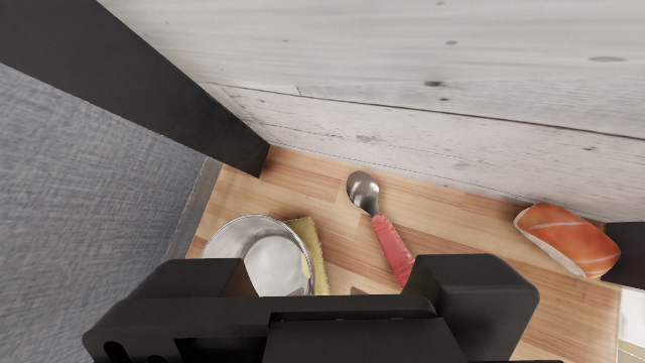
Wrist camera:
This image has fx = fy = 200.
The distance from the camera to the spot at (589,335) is 15.4cm.
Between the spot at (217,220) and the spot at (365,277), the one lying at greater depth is the spot at (217,220).
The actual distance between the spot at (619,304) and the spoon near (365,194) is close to 20.5cm.
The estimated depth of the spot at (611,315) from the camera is 15.4cm.
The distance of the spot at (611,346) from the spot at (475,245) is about 10.4cm.
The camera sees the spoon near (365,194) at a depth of 20.4cm.
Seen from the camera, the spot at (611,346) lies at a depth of 15.0cm.
